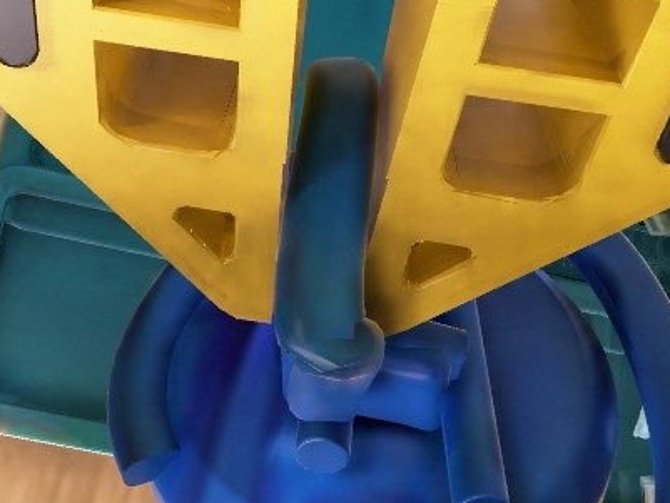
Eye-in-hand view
Find the depth of the point at x=179, y=92.
=> Estimated at 0.115 m.
what is distance of the blue suction cup near x=458, y=426 to the camera
=> Looks like 0.132 m.
The point at x=523, y=279 vs the point at x=39, y=104: is the first one farther from the camera? Write 1 for yes and 0 for no.
=> 1
